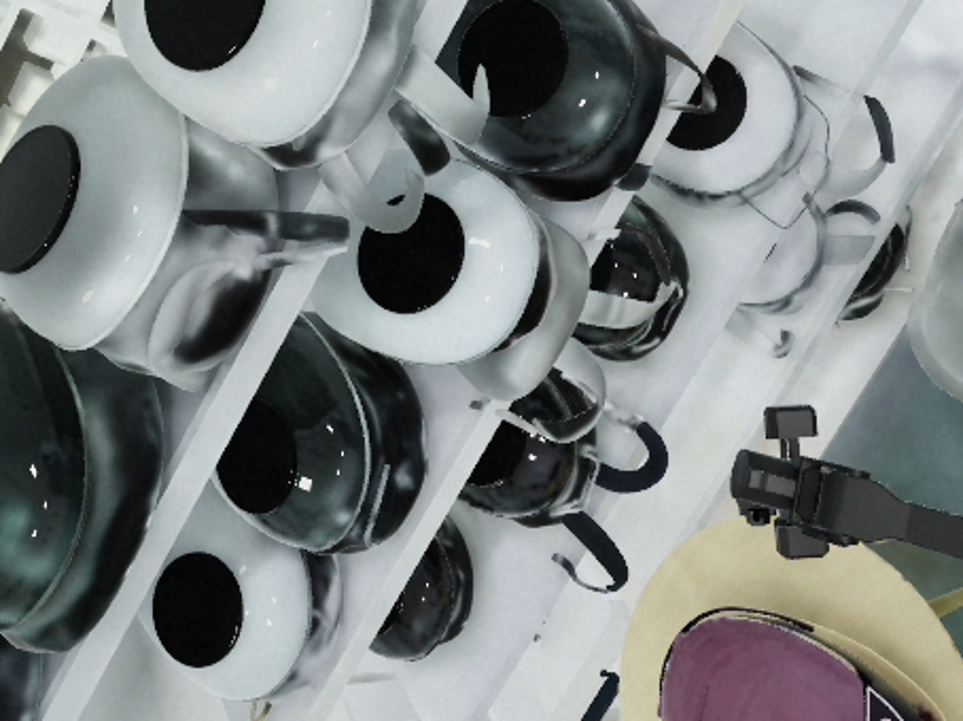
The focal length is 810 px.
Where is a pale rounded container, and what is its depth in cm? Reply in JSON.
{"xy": [160, 194], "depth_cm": 89.2}
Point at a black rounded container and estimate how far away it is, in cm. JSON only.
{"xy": [505, 471], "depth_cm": 154.6}
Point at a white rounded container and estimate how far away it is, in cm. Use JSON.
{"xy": [743, 81], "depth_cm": 142.8}
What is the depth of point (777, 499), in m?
0.90
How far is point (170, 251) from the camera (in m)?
0.90
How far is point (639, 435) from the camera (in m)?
1.55
